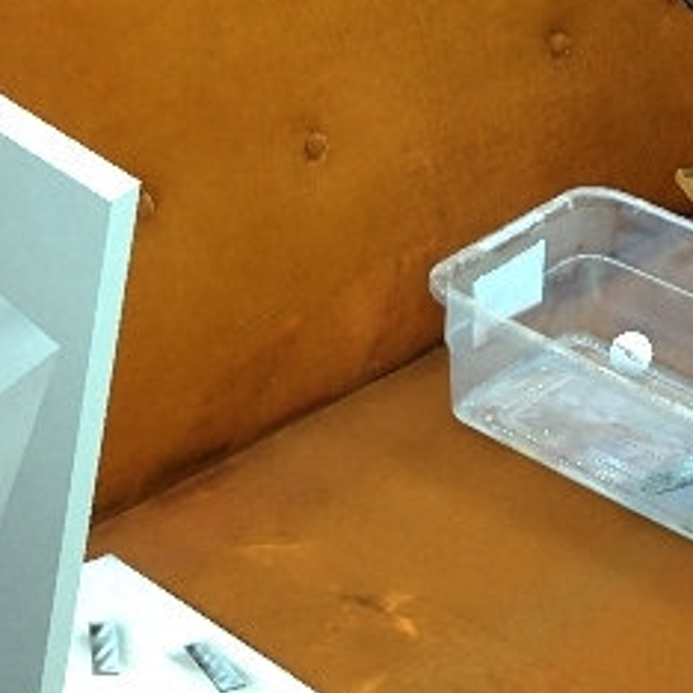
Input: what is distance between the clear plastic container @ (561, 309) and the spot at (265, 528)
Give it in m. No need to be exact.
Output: 0.4 m
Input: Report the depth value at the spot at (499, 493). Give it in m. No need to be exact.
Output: 2.6 m
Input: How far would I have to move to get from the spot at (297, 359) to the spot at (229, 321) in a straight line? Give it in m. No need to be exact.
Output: 0.1 m
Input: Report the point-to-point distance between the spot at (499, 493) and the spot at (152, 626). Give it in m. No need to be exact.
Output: 0.4 m
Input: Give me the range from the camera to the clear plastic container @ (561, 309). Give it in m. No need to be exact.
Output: 2.8 m
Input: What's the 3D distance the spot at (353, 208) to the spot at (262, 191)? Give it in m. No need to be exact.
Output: 0.1 m
